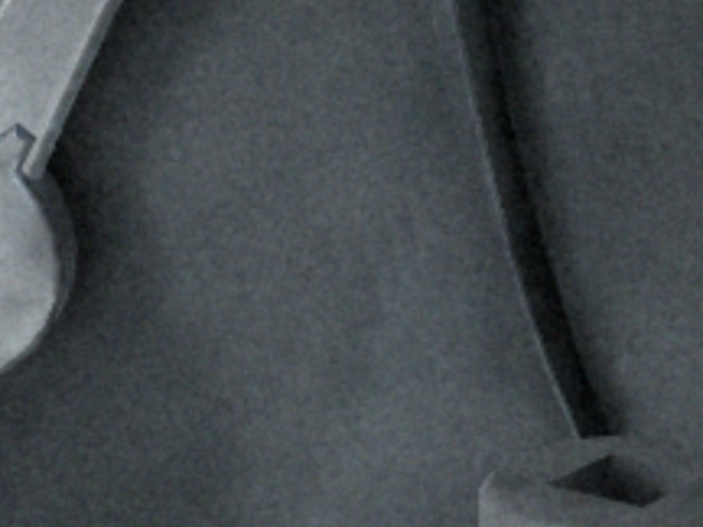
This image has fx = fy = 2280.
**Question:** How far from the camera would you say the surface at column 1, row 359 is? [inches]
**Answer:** Depth: 9.0 inches.

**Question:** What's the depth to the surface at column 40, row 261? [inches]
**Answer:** Roughly 8.8 inches.

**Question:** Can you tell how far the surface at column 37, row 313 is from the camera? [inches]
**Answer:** It's about 8.9 inches away.

